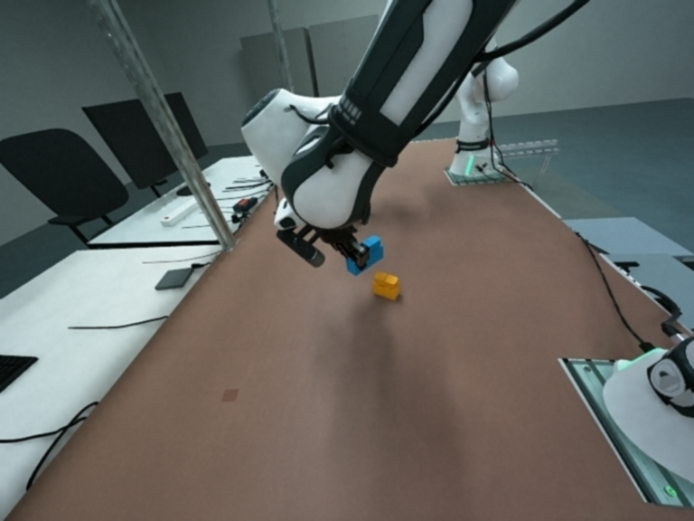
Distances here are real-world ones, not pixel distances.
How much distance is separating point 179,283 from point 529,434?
0.934m

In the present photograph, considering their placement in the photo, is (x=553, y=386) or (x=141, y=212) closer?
(x=553, y=386)

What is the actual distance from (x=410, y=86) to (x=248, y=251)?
0.814 metres

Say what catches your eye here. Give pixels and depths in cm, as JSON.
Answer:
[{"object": "power strip", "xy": [191, 206], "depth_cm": 120.0}, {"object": "yellow block", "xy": [385, 283], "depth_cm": 59.3}]

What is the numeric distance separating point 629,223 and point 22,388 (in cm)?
270.7

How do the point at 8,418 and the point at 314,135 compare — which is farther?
the point at 8,418

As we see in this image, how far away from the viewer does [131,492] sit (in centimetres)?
37.5

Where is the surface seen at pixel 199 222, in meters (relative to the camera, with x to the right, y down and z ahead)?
(-0.701, -0.182, 1.117)

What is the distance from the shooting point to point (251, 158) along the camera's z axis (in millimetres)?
1885

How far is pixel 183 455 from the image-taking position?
15.94 inches

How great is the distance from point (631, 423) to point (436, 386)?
0.868ft

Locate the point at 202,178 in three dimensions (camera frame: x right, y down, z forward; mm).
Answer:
(-455, -258, 743)

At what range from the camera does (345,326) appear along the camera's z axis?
569 mm

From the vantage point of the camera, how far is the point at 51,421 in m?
0.484

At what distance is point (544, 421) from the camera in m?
0.386

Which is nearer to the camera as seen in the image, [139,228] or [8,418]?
[8,418]

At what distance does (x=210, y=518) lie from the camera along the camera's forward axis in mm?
343

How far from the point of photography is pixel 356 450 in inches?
15.11
